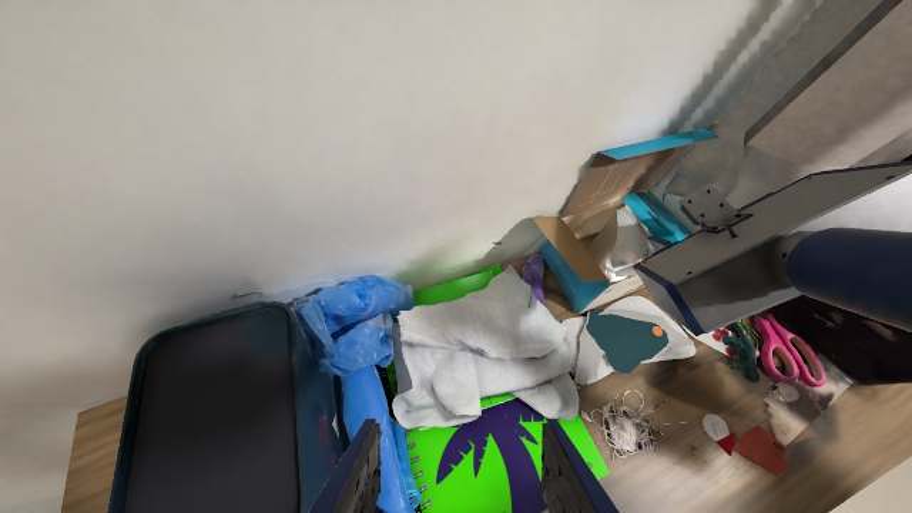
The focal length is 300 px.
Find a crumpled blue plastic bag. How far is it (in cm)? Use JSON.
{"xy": [345, 324], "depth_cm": 33.3}
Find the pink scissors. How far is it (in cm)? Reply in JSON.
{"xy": [790, 356], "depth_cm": 40.4}
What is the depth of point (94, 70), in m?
0.125
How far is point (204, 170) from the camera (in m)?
0.178
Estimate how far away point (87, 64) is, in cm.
12.3
